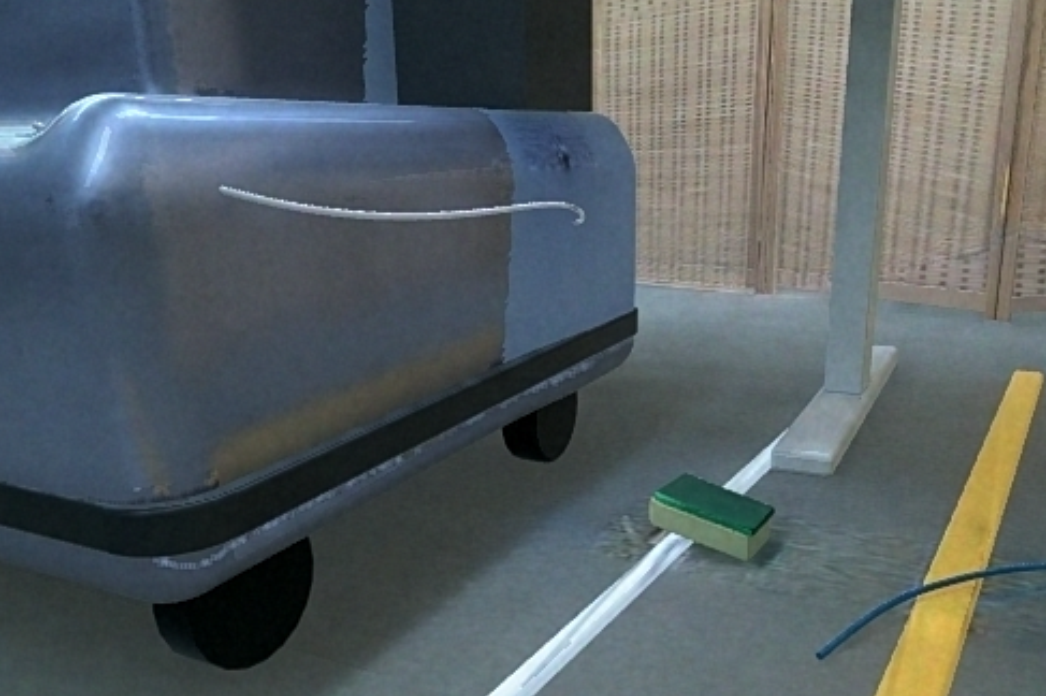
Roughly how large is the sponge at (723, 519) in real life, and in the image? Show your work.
True size ~ 11.3 cm
Edges: (655, 493), (768, 537)
Apparent size = sqrt((768 - 655)**2 + (537 - 493)**2) = 121 px
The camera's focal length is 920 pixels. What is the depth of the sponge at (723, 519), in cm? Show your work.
Depth = focal length * true size / apparent size = 920 * 11.3 / 121 = 85.9 cm
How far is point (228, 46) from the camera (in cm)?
72.7
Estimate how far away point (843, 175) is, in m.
1.170
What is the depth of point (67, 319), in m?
0.489
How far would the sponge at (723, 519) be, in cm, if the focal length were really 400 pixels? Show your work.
Depth = focal length * true size / apparent size = 400 * 11.3 / 121 = 37.4 cm
